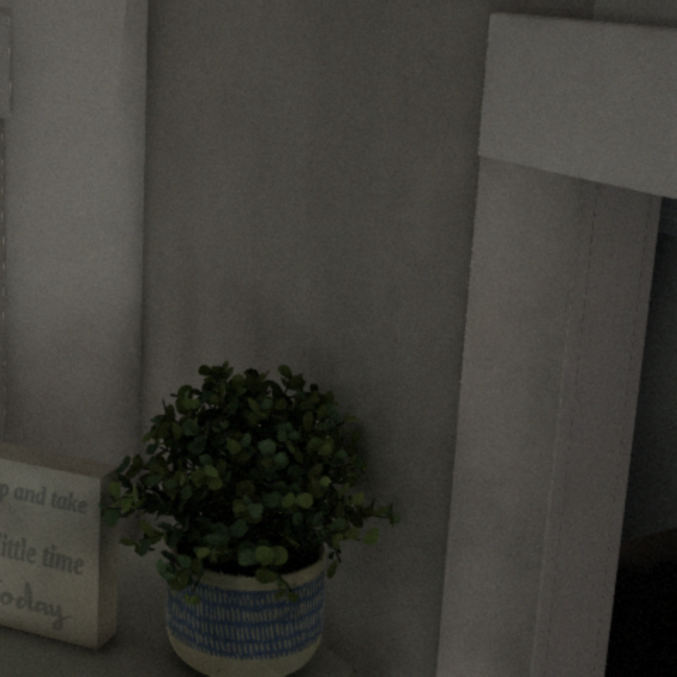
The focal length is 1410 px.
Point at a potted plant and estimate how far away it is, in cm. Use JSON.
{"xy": [261, 552], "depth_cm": 116.8}
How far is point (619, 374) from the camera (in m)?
1.092
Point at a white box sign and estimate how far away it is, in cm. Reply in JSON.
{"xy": [10, 552], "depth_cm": 133.7}
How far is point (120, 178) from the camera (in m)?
1.632
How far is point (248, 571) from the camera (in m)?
1.264
